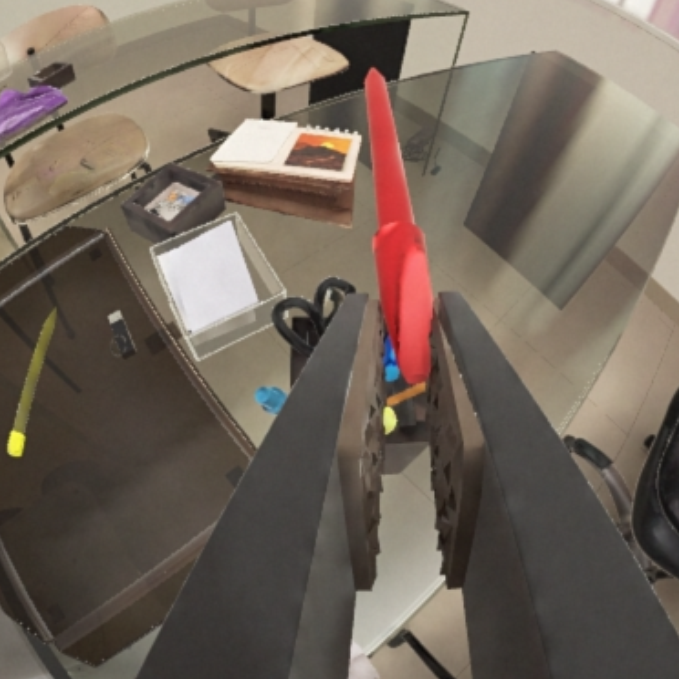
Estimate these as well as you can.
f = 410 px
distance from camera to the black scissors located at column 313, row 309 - 23.2 centimetres
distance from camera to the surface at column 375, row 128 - 10.6 centimetres
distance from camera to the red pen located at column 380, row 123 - 10.7 centimetres
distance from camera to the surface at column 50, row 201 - 81.7 centimetres
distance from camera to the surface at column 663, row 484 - 52.0 centimetres
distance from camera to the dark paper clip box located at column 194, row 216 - 37.7 centimetres
